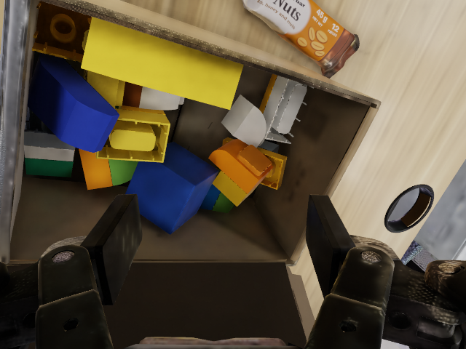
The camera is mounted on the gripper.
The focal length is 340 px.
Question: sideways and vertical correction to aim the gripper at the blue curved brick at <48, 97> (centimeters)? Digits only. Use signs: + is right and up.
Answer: (-10.7, +3.1)

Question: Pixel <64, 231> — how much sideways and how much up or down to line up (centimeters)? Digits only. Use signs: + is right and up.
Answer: (-11.8, -6.6)

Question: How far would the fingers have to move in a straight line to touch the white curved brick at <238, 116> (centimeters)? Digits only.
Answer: 17.5

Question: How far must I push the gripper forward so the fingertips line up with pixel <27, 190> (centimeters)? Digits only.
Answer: 11.7

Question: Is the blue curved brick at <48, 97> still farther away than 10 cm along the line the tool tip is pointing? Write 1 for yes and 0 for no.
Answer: 0

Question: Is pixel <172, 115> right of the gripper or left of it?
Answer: left

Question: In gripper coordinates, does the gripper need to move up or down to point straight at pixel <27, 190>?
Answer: down

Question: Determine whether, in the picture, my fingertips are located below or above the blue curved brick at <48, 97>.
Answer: below

